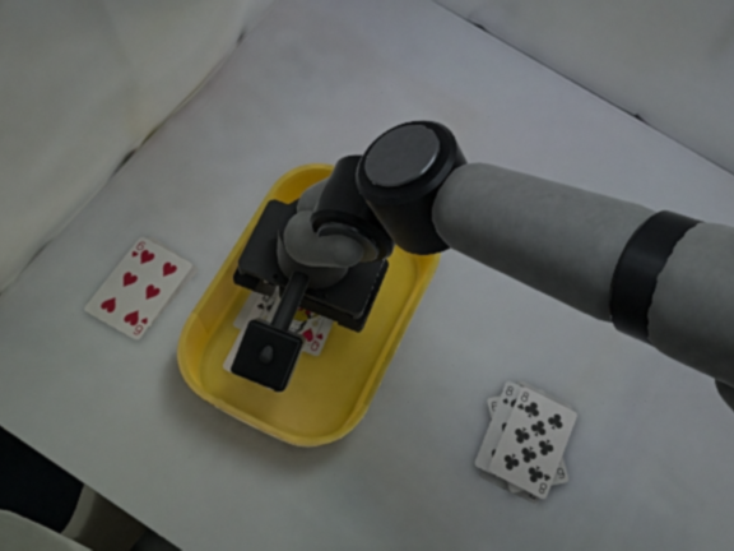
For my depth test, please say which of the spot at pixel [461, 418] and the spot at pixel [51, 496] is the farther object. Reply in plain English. Of the spot at pixel [461, 418] and the spot at pixel [51, 496], the more remote from the camera is the spot at pixel [51, 496].
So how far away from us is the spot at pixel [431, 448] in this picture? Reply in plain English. The spot at pixel [431, 448] sits 69.0 cm from the camera.
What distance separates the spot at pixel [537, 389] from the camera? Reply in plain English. The spot at pixel [537, 389] appears at a camera distance of 71.7 cm.
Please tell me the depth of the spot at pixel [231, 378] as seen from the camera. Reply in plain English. The spot at pixel [231, 378] has a depth from the camera of 69.2 cm.
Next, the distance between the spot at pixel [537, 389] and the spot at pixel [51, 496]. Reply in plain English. distance from the spot at pixel [537, 389] to the spot at pixel [51, 496] is roughly 77.4 cm
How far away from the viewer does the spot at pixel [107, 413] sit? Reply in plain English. The range from the camera to the spot at pixel [107, 413] is 67.2 cm.
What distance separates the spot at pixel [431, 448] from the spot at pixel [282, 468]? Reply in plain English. The spot at pixel [431, 448] and the spot at pixel [282, 468] sit about 12.7 cm from each other.
